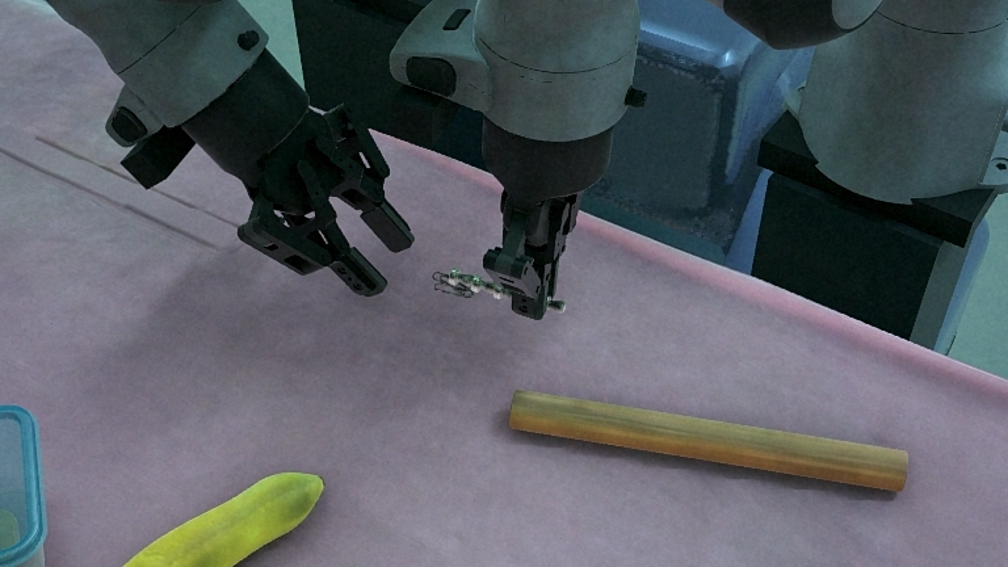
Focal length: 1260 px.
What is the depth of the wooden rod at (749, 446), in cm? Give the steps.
True span: about 24.5 cm
Opposite edges: (510, 407), (906, 472)
Span in the image = sqrt((906 - 510)^2 + (472 - 407)^2) = 401 px
Distance from the camera = focal length * true span / span in the image = 1260 * 24.5 / 401 = 77.0 cm
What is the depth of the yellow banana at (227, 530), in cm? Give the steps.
True span: about 3.4 cm
Opposite edges: (215, 508), (243, 559)
Span in the image = sqrt((243 - 215)^2 + (559 - 508)^2) = 58 px
Distance from the camera = focal length * true span / span in the image = 1260 * 3.4 / 58 = 73.9 cm
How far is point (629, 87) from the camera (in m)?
0.683
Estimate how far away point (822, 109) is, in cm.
96.0
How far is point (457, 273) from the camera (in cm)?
84.0
